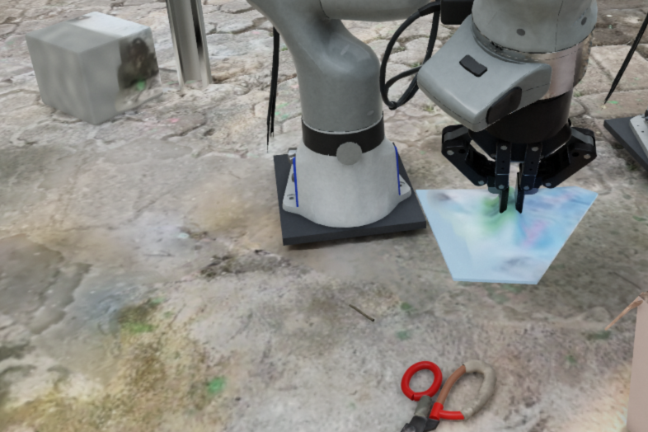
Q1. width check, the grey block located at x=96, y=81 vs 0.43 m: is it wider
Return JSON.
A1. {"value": false}

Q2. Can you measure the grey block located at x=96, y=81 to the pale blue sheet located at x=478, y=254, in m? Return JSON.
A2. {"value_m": 0.949}

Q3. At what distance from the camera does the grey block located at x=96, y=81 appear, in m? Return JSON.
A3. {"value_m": 1.395}

